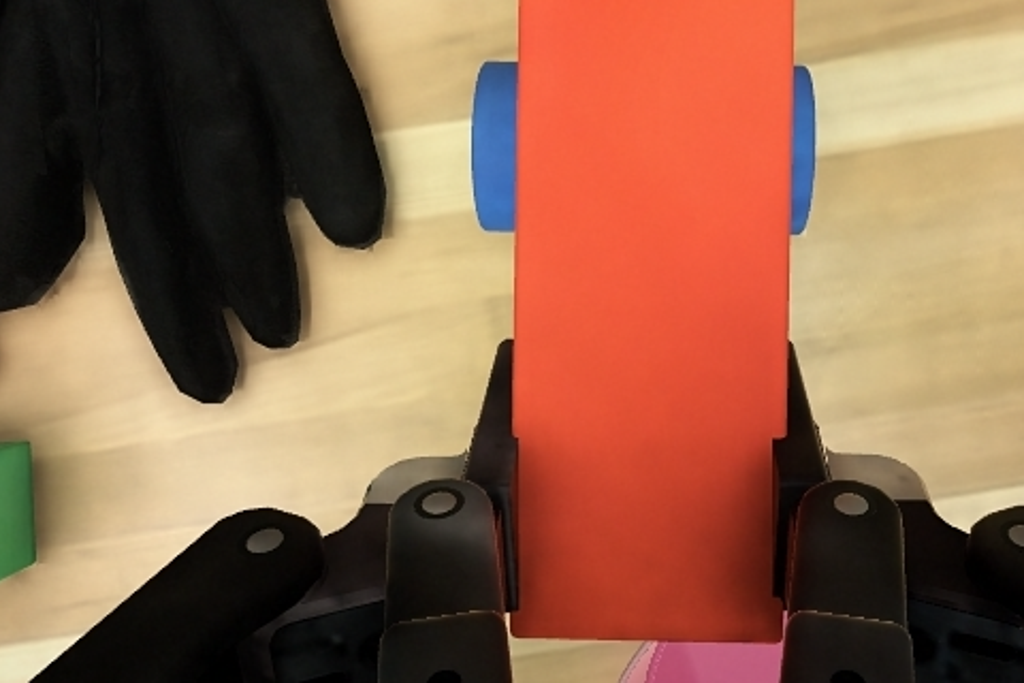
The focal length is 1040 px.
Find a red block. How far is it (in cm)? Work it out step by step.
Position in the image: (611, 357)
Endpoints: (514, 233), (789, 237)
Size in the image = sqrt((789 - 514)^2 + (237 - 233)^2) = 275 px
Actual size: about 3.6 cm
Distance = focal length * actual size / size in the image = 1040 * 3.6 / 275 = 13.6 cm
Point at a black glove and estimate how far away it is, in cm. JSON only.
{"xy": [193, 163], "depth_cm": 28.8}
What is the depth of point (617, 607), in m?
0.136
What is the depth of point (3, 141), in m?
0.286
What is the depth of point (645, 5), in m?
0.135
